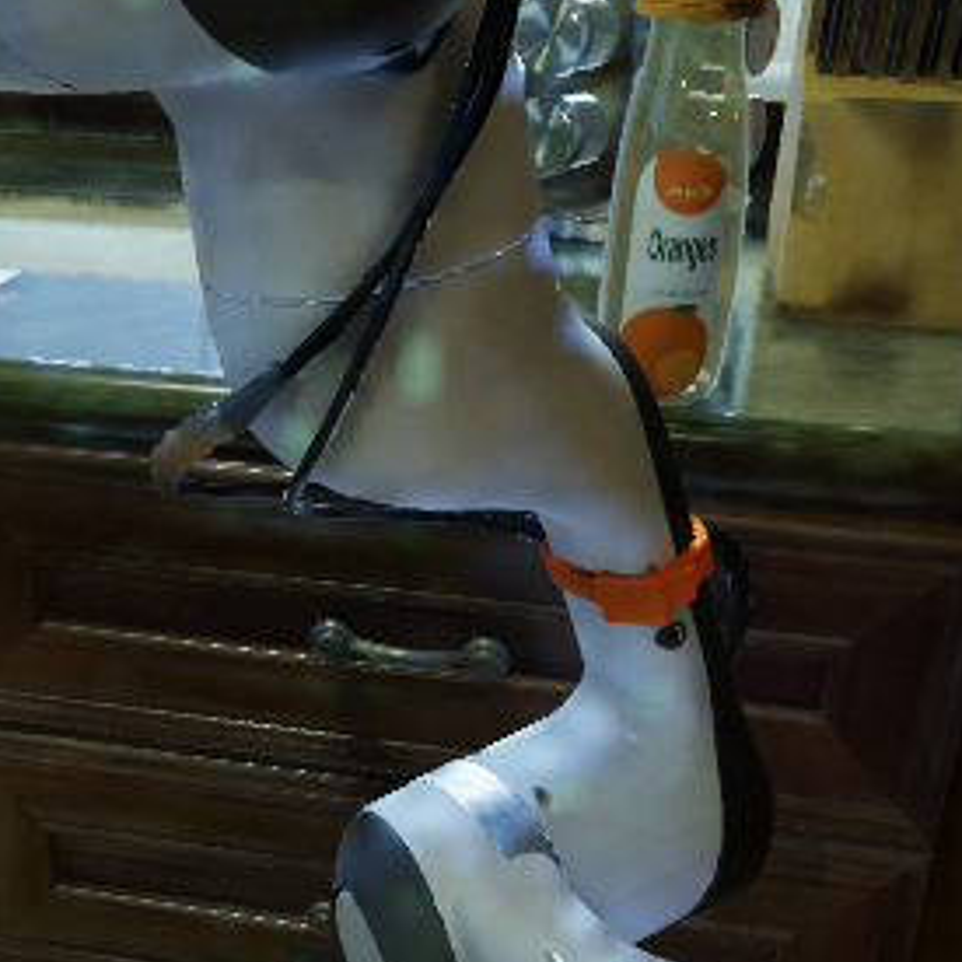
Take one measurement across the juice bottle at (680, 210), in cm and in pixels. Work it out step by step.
True span ≈ 5.7 cm
Edges: (612, 203), (745, 218)
Span in pixels = sqrt((745 - 612)^2 + (218 - 203)^2) = 134 px
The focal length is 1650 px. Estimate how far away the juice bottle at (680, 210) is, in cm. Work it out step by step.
Distance = focal length * true span / span in pixels = 1650 * 5.7 / 134 = 70.2 cm
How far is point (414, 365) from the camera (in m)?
0.49
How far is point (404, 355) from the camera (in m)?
0.48
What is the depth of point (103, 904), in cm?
93.5
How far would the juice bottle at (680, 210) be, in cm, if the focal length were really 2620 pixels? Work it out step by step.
Distance = focal length * true span / span in pixels = 2620 * 5.7 / 134 = 111.4 cm
